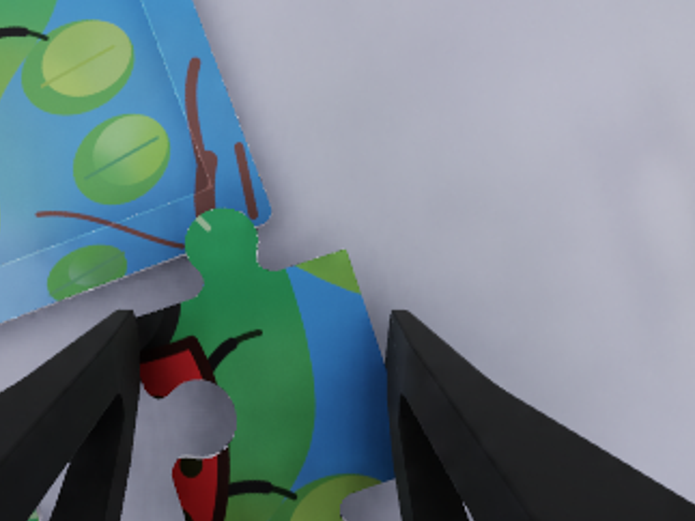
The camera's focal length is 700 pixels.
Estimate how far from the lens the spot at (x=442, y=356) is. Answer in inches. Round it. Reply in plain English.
The distance from the camera to the spot at (x=442, y=356) is 4 inches.
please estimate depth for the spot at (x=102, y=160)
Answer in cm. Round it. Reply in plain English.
Relative to the camera, the spot at (x=102, y=160) sits at a depth of 15 centimeters.
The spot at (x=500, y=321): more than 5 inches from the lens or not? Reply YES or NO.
YES
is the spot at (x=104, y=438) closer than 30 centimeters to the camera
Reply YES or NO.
YES
